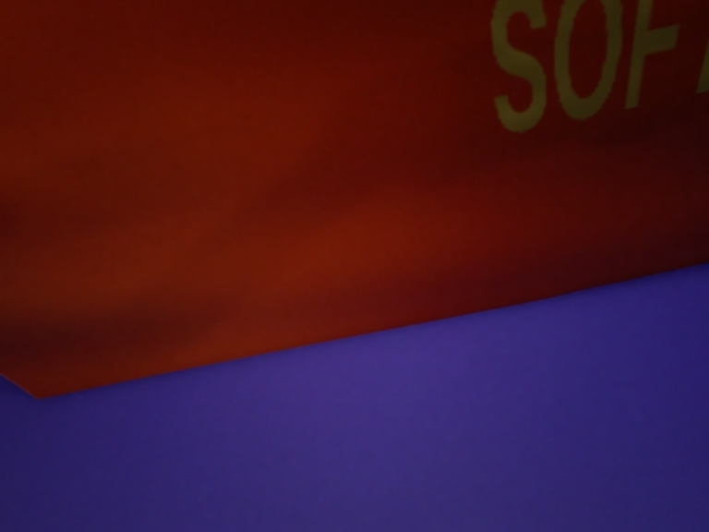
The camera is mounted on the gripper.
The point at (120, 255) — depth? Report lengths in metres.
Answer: Looks like 0.509 m.
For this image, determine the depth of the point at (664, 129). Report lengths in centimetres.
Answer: 44.1 cm, roughly.
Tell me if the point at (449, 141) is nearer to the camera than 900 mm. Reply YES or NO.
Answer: YES
